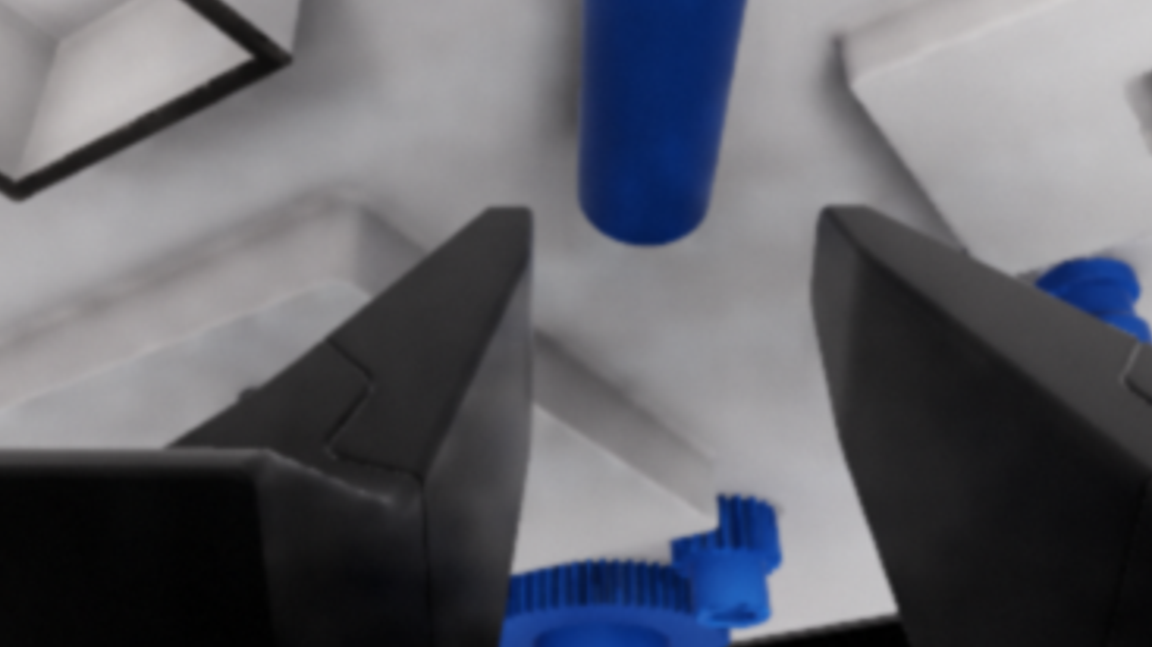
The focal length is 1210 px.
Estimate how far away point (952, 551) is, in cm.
8.0
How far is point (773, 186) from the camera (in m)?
0.158
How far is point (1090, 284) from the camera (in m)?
0.170
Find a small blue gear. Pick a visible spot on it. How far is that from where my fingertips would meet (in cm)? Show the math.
Where the fingertips would meet: at (672, 261), depth ≈ 11.1 cm
Small blue gear: at (736, 598), depth ≈ 23.3 cm
Forward = object depth - fingertip depth = 23.3 - 11.1 = 12.2 cm
Right of the fingertips ≈ 2.8 cm
Down from the fingertips ≈ 7.5 cm
Total distance = sqrt(forward^2 + right^2 + down^2) = sqrt(12.2^2 + 2.8^2 + 7.5^2) = 14.6 cm
